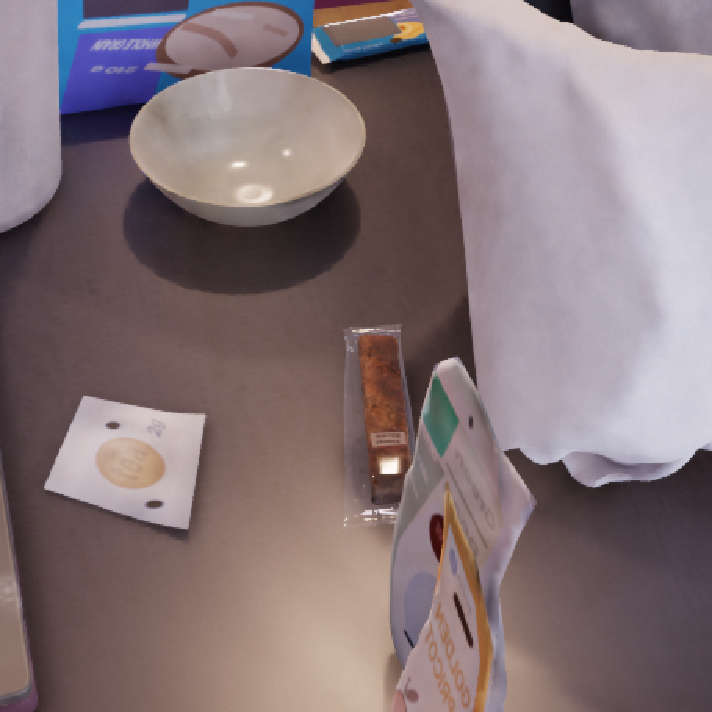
distance the wrapped snack bar at column 374, row 352 and the small white packet at column 108, row 453
I need it in cm. 17.6 centimetres
distance the white towel at column 689, row 219 and the small bowl at column 279, row 147
I need it in cm. 44.6 centimetres
distance the spot at pixel column 226, row 161 and the spot at pixel column 323, row 5
I need it in cm. 169.4 centimetres
distance the spot at pixel column 399, row 199 and the spot at pixel column 222, row 704
I need it in cm. 43.4 centimetres
distance the spot at pixel column 276, row 138 and the spot at pixel column 8, row 517
I need it in cm. 39.0 centimetres
Could you figure out which of the small bowl at column 279, row 147 and the wrapped snack bar at column 374, row 352 is farther away? the small bowl
I want to know how far the white towel at column 689, row 219 is from the camera. I need it in cm. 65.2 centimetres
